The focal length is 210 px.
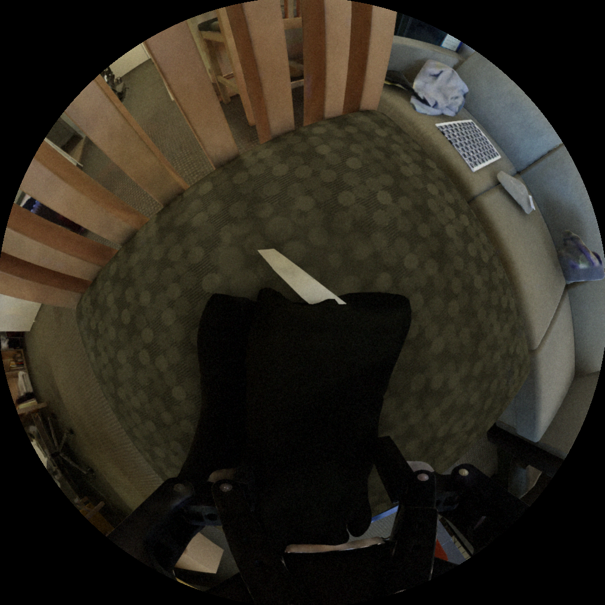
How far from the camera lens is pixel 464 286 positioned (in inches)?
5.76

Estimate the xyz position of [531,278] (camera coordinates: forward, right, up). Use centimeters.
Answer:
(40.0, 76.8, 8.0)

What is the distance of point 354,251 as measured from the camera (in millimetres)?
146

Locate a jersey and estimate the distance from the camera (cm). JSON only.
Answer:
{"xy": [422, 103], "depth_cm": 40.6}

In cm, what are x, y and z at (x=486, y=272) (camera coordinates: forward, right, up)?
(14.9, 18.0, 2.9)

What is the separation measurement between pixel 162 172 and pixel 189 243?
7.1cm

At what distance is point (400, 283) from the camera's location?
14.5 cm

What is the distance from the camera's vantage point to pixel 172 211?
15.1 centimetres

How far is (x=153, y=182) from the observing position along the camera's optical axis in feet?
0.417

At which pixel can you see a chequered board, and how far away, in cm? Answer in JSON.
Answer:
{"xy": [467, 146], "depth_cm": 42.4}

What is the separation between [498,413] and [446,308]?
16.7 cm

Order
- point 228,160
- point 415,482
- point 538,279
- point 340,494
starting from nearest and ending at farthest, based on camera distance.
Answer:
point 415,482 < point 340,494 < point 228,160 < point 538,279

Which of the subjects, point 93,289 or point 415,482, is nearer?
point 415,482

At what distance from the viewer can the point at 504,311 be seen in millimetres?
148

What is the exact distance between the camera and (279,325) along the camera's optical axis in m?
0.074

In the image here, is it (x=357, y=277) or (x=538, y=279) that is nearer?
(x=357, y=277)

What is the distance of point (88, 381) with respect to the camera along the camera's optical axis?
0.806 meters

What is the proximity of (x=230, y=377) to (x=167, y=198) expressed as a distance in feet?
0.560

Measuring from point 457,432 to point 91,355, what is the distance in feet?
1.284
